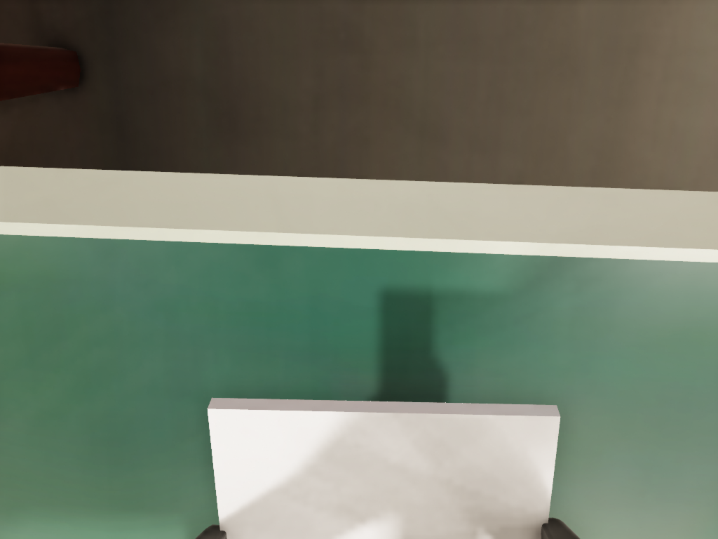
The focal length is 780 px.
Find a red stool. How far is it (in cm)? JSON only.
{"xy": [26, 79], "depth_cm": 74.9}
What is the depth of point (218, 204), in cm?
13.6
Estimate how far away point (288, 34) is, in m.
0.83
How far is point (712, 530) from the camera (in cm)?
14.4
